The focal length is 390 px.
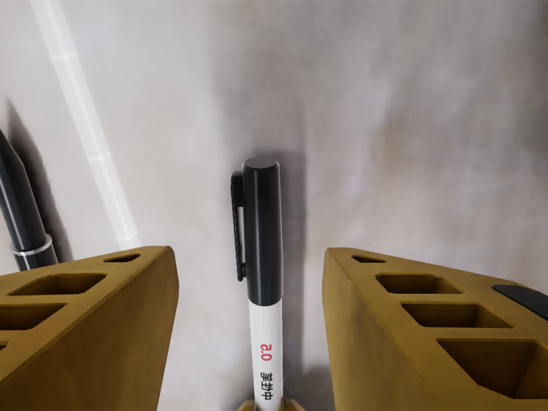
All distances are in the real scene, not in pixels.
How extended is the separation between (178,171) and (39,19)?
4.9 cm

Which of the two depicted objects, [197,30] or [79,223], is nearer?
[197,30]

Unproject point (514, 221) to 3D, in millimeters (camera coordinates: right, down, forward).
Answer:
(72, 5, 115)

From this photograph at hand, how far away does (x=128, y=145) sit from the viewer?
0.351ft

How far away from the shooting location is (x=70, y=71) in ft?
0.322

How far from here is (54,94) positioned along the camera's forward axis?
101 millimetres

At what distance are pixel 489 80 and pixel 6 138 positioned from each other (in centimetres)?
12.6

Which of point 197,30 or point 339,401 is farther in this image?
point 197,30

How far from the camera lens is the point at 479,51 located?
0.305 feet

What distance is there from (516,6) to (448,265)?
74 millimetres

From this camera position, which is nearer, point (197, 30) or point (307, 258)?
point (197, 30)

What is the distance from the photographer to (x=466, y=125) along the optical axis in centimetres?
10.2

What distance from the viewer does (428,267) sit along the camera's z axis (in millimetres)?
66

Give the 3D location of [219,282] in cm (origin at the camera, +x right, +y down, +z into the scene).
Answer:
(-1.8, 2.6, 12.9)

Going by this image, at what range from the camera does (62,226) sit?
12.0 centimetres

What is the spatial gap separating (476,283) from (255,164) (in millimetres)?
56

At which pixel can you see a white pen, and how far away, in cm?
(271, 321), 11.5 cm

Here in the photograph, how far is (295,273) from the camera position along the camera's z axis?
0.415 ft
